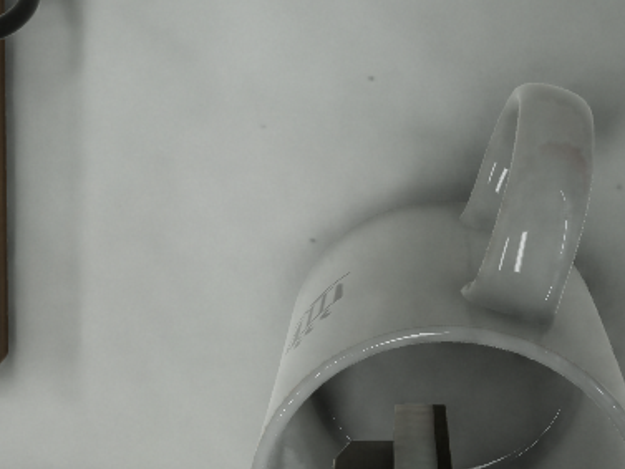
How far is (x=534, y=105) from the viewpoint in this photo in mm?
266

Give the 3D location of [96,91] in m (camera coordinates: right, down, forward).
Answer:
(-0.056, -0.037, 0.333)

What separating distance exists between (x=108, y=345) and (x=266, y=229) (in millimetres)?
56

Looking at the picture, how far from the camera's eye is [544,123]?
25.9 cm

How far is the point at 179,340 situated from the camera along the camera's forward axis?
0.35m

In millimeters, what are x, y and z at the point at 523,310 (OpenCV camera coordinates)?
(41, 15, 249)

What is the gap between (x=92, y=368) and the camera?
0.35 metres

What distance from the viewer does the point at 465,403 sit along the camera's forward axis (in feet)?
1.11

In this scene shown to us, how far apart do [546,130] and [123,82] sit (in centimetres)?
12.2

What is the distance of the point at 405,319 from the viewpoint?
0.25 metres

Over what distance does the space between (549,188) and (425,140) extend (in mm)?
85

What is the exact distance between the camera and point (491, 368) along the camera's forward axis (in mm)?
335

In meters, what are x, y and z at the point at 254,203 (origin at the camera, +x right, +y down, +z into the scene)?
(-0.015, -0.008, 0.337)

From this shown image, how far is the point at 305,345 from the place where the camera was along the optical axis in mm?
269

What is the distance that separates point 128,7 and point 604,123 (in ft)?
0.40

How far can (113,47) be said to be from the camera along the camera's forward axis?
1.081ft
